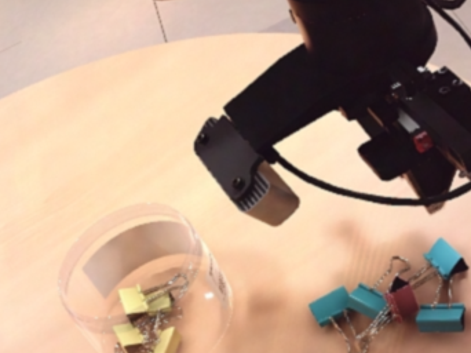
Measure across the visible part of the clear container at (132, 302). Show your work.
Physical span ≈ 9.6 cm
Edges: (88, 339), (206, 244)
Span in the image = √((206 - 88)² + (339 - 244)²) = 151 px
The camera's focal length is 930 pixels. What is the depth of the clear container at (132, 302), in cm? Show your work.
Depth = focal length · physical span / span in the image = 930 · 9.6 / 151 = 59.1 cm
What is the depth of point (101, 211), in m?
0.750
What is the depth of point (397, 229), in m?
0.607
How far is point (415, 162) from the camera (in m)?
0.439
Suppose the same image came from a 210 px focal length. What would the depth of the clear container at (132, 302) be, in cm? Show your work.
Depth = focal length · physical span / span in the image = 210 · 9.6 / 151 = 13.4 cm
